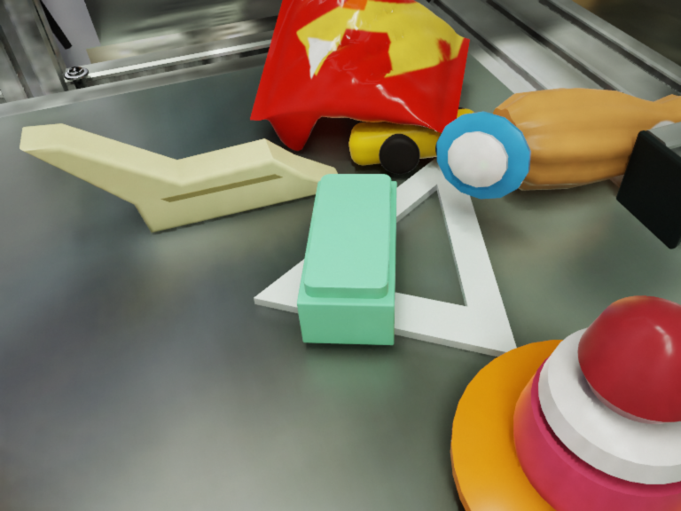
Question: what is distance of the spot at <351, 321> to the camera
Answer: About 0.17 meters.

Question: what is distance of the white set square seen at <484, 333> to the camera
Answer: About 0.17 meters.

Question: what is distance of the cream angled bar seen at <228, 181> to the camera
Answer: About 0.21 meters.

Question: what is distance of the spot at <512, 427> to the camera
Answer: About 0.14 meters.

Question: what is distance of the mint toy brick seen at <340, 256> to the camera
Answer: About 0.17 meters.

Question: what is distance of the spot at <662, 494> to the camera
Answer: About 0.11 meters.

